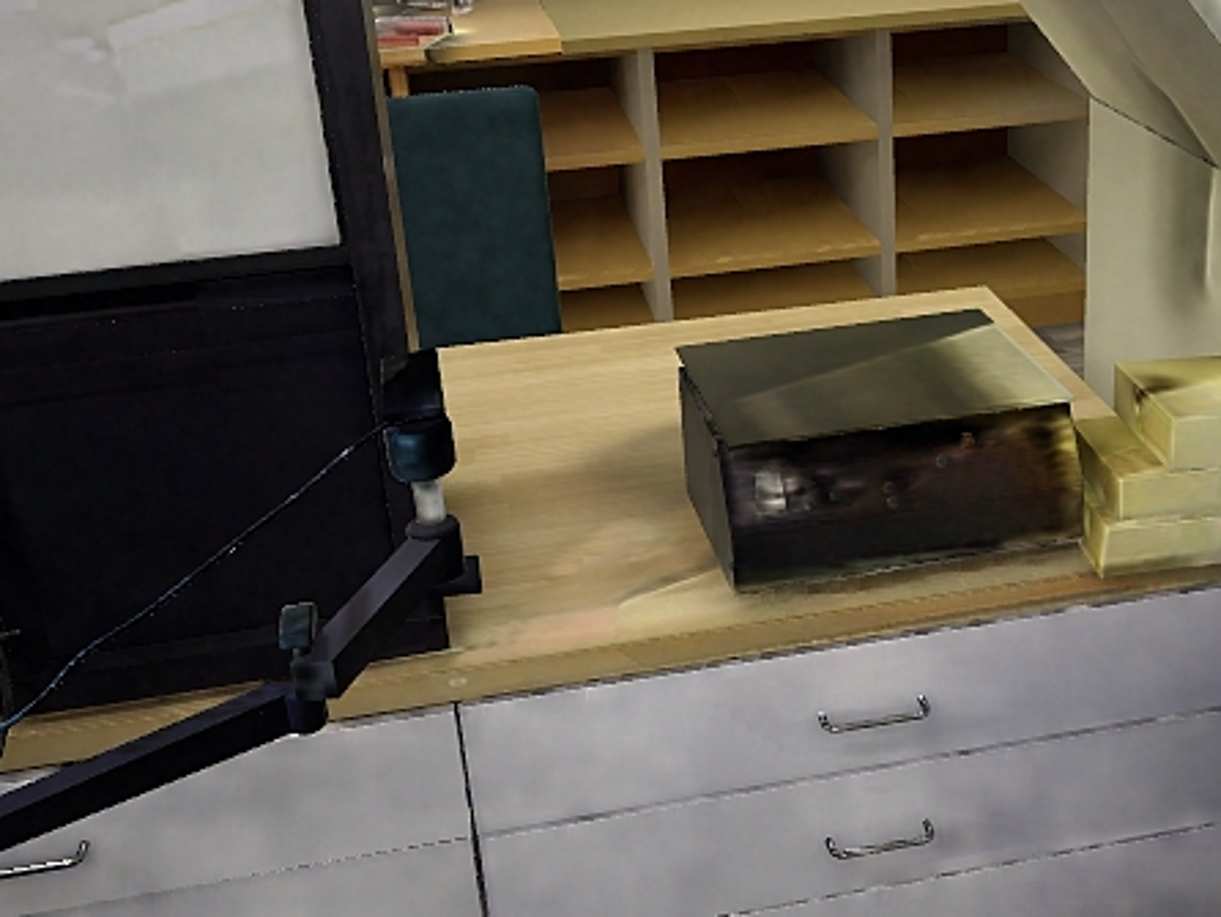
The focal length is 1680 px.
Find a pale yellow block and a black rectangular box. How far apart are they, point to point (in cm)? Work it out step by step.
Pale yellow block: pixel (1121, 488), depth ≈ 160.2 cm
Black rectangular box: pixel (841, 381), depth ≈ 165.0 cm
Gap in the image plane ≈ 28.5 cm
Depth gap = 165.0 − 160.2 = 4.8 cm
Straight-line distance = √(gap in the image plane² + depth gap²) = √(28.5² + 4.8²) = 28.9 cm
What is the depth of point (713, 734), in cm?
159.7
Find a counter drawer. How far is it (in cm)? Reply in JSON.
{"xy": [1178, 636], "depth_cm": 168.5}
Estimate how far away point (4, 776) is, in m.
1.45
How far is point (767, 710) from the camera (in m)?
1.60
